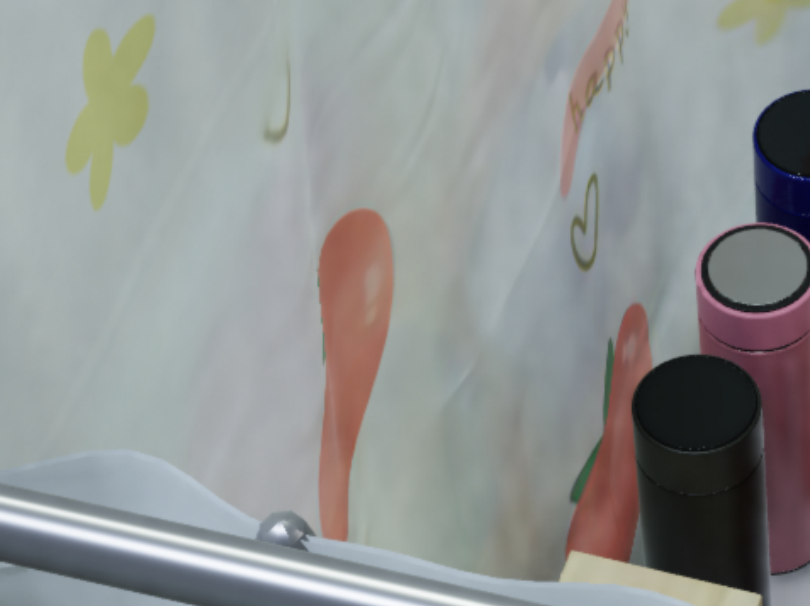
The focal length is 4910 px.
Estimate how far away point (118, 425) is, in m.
1.85
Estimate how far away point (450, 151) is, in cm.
224.1
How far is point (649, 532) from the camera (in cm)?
245.4
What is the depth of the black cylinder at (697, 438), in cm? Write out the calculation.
Physical size ≈ 7.0 cm
Edges: (697, 355), (697, 493)
Apparent size = 493 − 355 = 138 px
Depth = focal length × physical size / apparent size = 4910 × 7.0 / 138 = 249.1 cm
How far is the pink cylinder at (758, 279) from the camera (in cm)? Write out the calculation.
Physical size ≈ 6.8 cm
Edges: (758, 222), (758, 352)
Apparent size = 352 − 222 = 130 px
Depth = focal length × physical size / apparent size = 4910 × 6.8 / 130 = 256.8 cm
